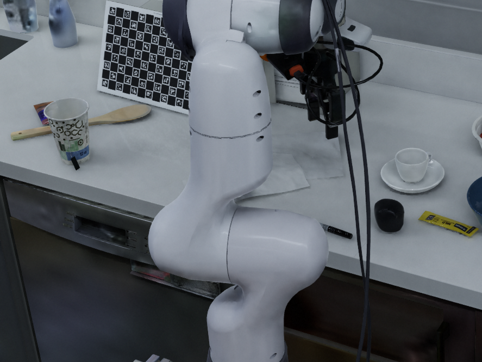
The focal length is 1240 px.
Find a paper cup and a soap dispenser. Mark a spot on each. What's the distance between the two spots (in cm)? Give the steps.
Paper cup: pixel (73, 135), depth ≈ 246.6 cm
Soap dispenser: pixel (66, 37), depth ≈ 295.8 cm
Offset across the image ≈ 25.7 cm
Depth offset = 295.8 - 246.6 = 49.2 cm
Straight-line distance = √(offset across the image² + depth offset²) = √(25.7² + 49.2²) = 55.5 cm
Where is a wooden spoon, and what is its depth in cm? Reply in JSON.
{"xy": [121, 112], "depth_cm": 266.9}
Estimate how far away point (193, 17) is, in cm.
164.2
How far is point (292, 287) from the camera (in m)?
1.713
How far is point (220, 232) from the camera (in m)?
1.700
